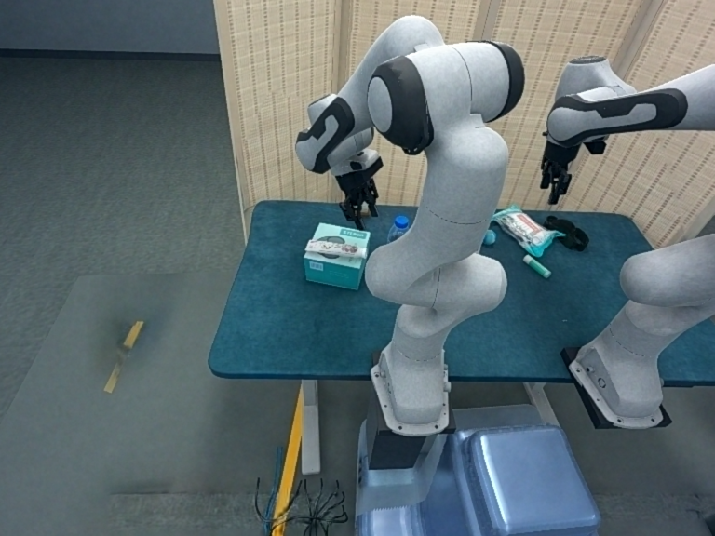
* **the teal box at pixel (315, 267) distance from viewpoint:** 1161 millimetres
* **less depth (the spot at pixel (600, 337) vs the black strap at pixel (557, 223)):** the spot at pixel (600, 337)
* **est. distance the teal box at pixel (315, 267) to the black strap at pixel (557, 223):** 897 millimetres
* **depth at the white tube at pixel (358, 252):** 1130 millimetres
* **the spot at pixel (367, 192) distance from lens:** 1070 millimetres
